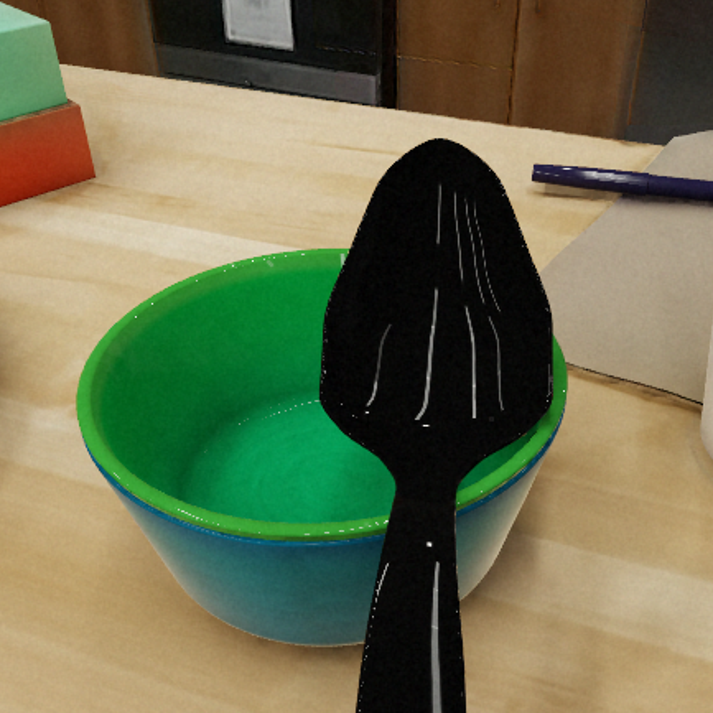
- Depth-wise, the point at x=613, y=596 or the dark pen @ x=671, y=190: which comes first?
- the point at x=613, y=596
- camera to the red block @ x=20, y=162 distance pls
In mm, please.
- 434 millimetres
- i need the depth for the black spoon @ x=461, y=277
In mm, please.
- 222 millimetres
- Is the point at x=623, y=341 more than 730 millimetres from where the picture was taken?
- no
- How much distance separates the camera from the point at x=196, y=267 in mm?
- 386 millimetres
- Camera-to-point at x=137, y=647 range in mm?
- 226 millimetres
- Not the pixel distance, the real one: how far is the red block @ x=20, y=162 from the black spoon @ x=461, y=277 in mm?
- 285 millimetres
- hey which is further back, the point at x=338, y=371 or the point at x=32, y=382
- the point at x=32, y=382
